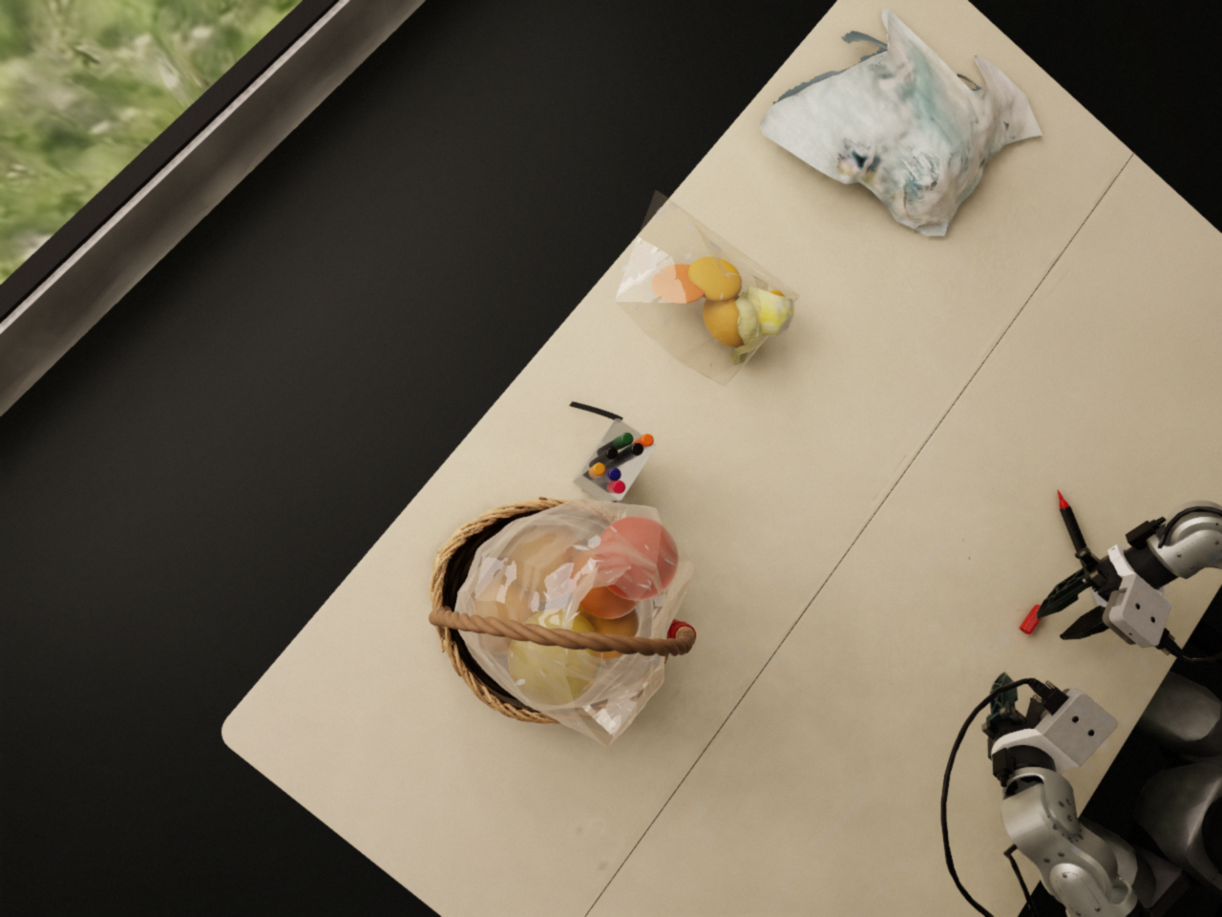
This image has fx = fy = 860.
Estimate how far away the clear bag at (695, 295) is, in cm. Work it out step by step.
Real size ≈ 17.1 cm
Endpoints: (633, 249), (761, 344)
Size in pixels = √((761 − 633)² + (344 − 249)²) = 159 px
Depth = focal length × real size ÷ size in pixels = 860 × 17.1 ÷ 159 = 92.5 cm
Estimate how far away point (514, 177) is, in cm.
177.7
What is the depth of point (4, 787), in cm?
150.4
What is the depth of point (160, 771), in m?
1.548
